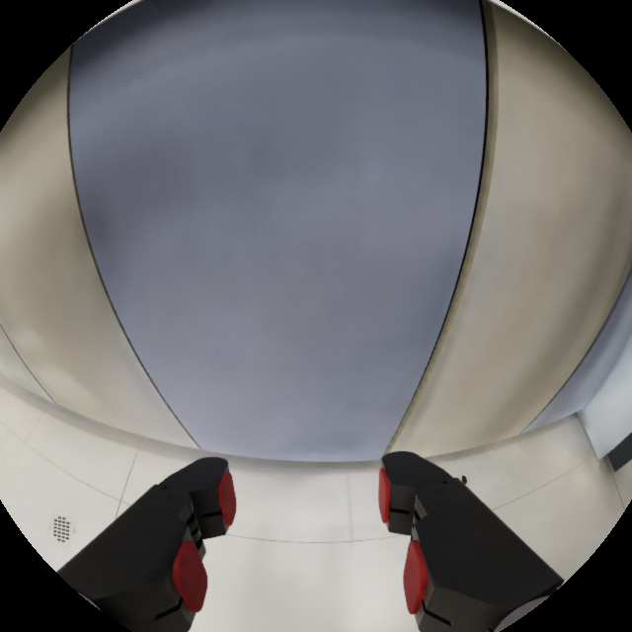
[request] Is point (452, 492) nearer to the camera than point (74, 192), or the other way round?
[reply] Comparing point (74, 192) and point (452, 492), the smaller distance from the camera belongs to point (452, 492).
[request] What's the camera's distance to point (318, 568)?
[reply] Measured from the camera, point (318, 568) is 13.5 inches away.
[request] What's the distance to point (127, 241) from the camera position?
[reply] The distance from the camera to point (127, 241) is 8.4 inches.
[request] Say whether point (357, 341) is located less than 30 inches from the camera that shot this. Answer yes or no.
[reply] Yes.
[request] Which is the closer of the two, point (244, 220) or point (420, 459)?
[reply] Looking at point (244, 220) and point (420, 459), the camera sits closer to point (420, 459).
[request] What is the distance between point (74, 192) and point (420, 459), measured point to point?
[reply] The vector from point (74, 192) to point (420, 459) has a length of 16.7 inches.
